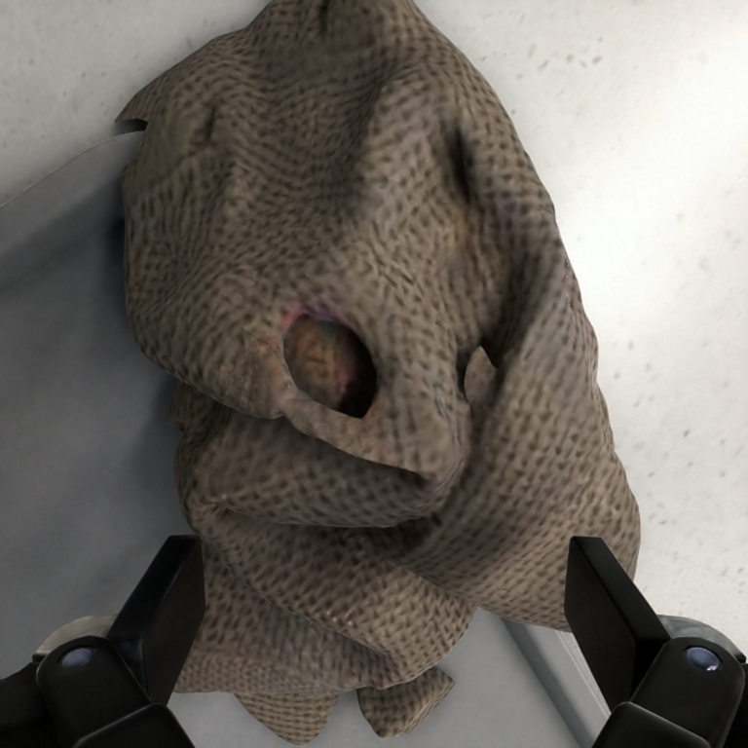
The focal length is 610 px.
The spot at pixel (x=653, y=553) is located 15.0 cm from the end effector's fingertips.
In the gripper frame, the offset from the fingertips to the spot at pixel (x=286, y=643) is 3.6 cm to the left, 7.7 cm down and 6.0 cm forward.
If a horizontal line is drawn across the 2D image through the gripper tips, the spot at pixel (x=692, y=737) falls below it.
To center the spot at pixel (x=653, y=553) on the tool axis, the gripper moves 11.3 cm to the right and 5.3 cm down.
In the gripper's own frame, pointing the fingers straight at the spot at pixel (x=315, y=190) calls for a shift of 1.9 cm to the left and 8.9 cm up.
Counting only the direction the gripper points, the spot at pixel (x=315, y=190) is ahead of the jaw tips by 3.5 cm.
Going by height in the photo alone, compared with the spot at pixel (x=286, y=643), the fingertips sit higher.
